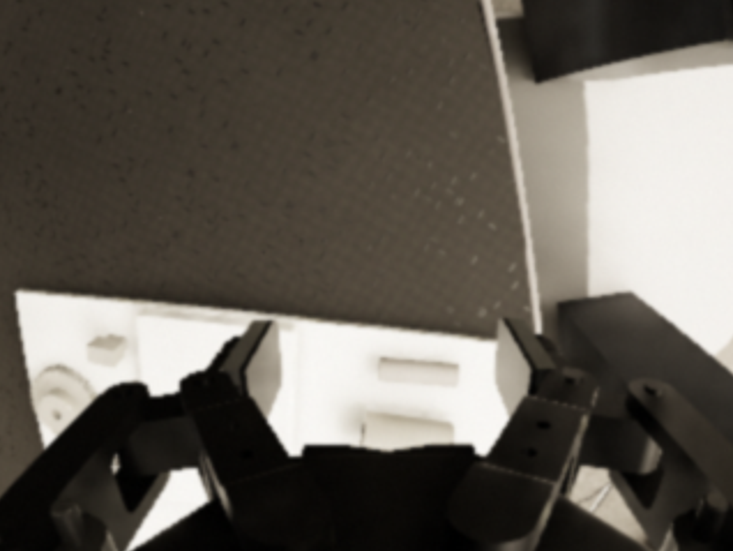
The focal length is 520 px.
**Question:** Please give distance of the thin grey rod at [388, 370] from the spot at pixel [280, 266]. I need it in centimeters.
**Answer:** ~9.2 centimeters

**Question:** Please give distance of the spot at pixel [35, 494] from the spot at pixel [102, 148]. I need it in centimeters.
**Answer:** ~28.3 centimeters

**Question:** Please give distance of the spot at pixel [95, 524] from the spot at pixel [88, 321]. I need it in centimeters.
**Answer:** ~29.2 centimeters

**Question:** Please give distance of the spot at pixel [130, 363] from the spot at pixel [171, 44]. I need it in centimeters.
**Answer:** ~21.2 centimeters

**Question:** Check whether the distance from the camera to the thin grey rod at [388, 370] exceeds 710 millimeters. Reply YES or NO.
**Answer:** NO

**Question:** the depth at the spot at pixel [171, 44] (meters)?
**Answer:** Somewhere near 0.282 meters.

